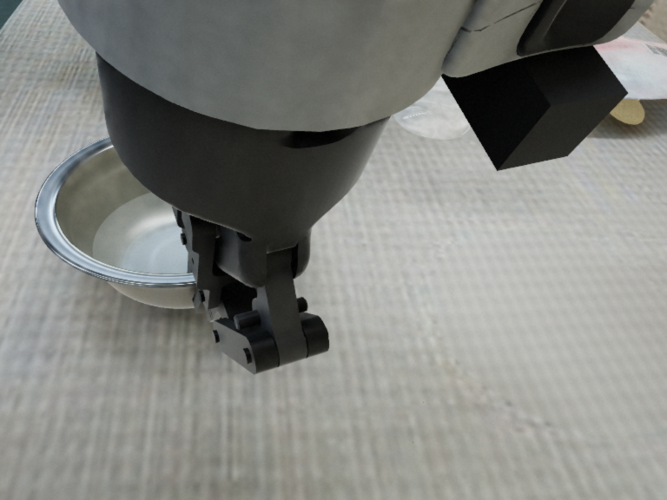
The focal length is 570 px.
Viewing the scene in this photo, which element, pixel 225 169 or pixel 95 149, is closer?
pixel 225 169

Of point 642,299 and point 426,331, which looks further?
point 642,299

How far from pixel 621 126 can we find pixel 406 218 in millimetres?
262

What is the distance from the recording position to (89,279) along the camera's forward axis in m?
0.31

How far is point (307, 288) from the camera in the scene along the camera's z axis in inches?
12.78

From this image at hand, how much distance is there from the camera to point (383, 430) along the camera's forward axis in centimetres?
26.4

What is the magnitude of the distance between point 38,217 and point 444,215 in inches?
9.69

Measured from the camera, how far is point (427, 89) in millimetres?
116

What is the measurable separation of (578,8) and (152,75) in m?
0.09

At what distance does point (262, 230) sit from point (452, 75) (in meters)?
0.06

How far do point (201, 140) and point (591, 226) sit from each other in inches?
13.66

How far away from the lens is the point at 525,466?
0.847 feet

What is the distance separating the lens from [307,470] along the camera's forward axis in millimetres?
246

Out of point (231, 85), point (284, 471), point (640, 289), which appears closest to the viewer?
point (231, 85)

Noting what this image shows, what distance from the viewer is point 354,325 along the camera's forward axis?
12.13 inches

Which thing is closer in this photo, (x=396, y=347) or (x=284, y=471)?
(x=284, y=471)

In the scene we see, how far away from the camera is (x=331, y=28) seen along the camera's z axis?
0.09 m

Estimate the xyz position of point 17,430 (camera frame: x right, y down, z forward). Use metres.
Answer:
(-0.136, 0.078, 0.245)

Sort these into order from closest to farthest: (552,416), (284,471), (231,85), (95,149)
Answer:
1. (231,85)
2. (284,471)
3. (552,416)
4. (95,149)

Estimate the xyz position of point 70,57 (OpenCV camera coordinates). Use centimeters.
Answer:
(-22.9, -16.8, 49.6)

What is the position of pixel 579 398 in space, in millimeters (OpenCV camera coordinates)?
(125, 76, 289)

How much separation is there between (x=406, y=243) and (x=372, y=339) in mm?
84

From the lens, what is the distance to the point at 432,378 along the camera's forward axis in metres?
0.29
